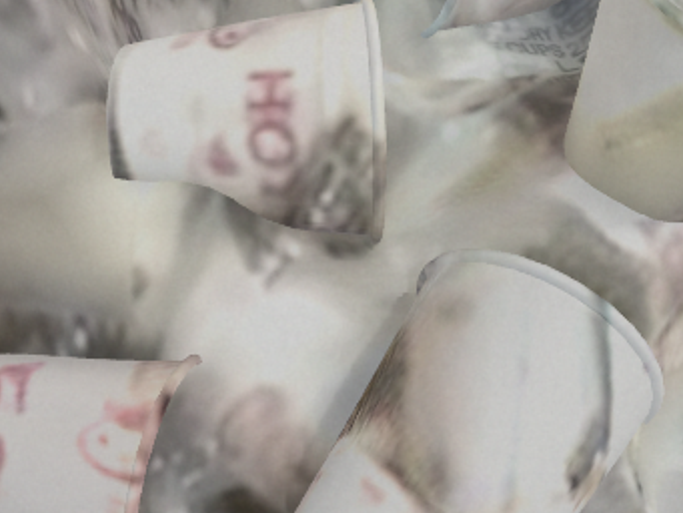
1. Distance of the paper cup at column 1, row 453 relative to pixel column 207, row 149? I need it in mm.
70 mm
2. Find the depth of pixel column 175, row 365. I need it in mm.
141 mm
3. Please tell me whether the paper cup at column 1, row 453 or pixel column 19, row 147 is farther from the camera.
pixel column 19, row 147
